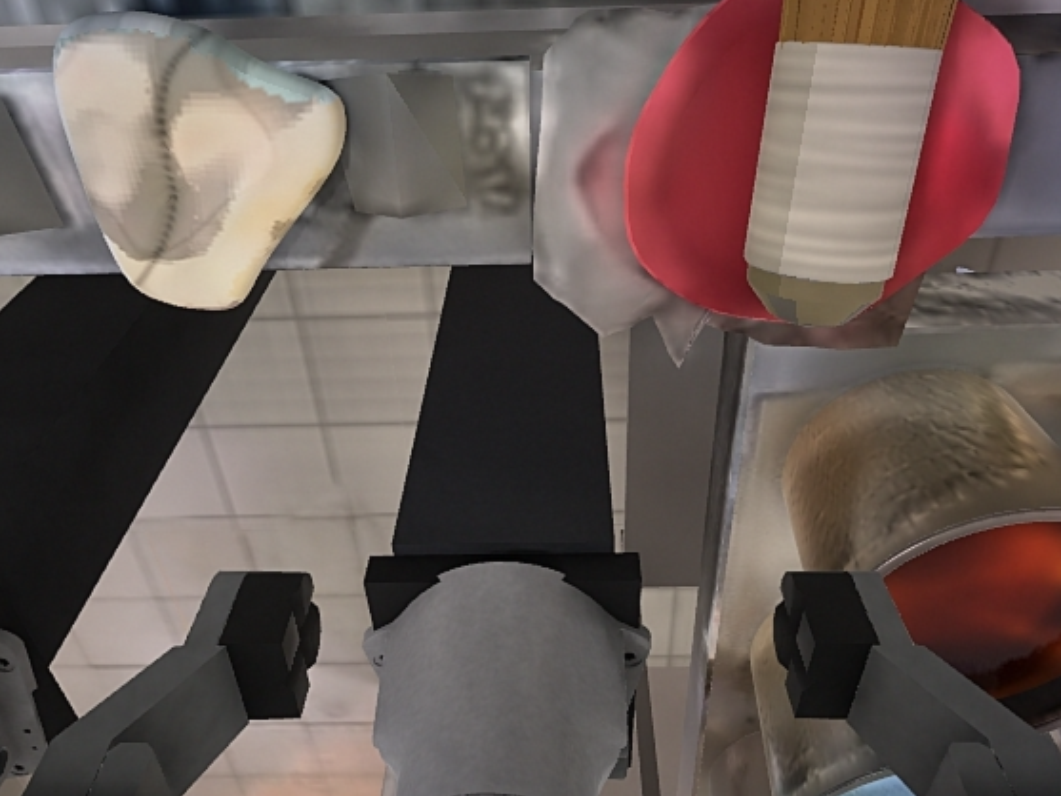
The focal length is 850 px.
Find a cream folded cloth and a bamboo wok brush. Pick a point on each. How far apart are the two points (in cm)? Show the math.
Cream folded cloth: at (183, 119), depth ≈ 28.1 cm
Bamboo wok brush: at (835, 265), depth ≈ 27.1 cm
Gap in the image plane ≈ 21.7 cm
Depth gap = 28.1 − 27.1 = 1.0 cm
Distance = √(gap in the image plane² + depth gap²) = √(21.7² + 1.0²) = 21.7 cm
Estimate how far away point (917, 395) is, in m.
0.435
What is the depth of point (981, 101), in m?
0.290
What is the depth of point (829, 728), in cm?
47.6
